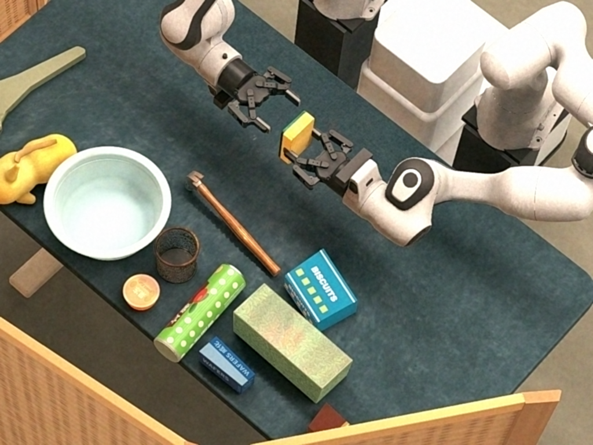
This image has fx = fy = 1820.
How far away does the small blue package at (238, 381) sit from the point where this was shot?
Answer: About 3.76 m from the camera.
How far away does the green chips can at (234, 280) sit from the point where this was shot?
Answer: About 3.85 m from the camera.
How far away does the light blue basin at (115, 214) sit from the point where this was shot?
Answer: About 3.98 m from the camera.
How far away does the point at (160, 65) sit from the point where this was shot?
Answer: About 4.16 m from the camera.
